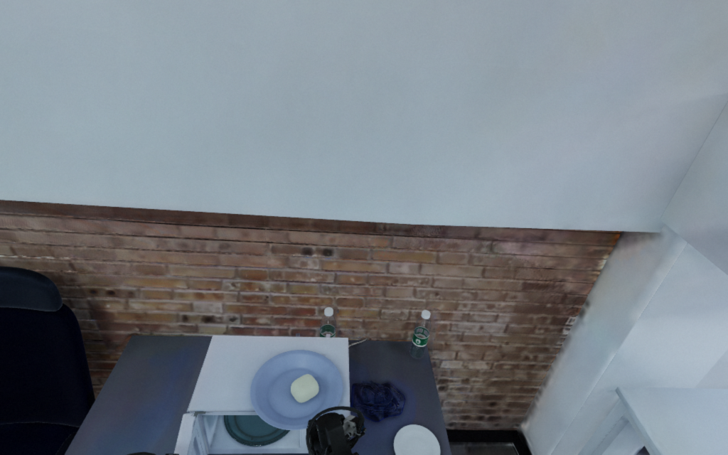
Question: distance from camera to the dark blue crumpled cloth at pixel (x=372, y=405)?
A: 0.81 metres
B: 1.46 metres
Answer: B

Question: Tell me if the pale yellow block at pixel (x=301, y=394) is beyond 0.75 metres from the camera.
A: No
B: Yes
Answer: B

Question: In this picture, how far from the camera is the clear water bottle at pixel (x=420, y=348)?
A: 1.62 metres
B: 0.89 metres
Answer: A

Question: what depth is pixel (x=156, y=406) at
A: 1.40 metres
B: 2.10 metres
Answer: A

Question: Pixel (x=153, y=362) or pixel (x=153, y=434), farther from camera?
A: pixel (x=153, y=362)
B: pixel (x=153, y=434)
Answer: A

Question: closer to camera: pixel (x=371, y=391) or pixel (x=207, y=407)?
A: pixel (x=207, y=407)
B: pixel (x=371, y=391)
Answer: A

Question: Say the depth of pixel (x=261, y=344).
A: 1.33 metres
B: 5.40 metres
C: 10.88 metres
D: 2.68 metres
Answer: A

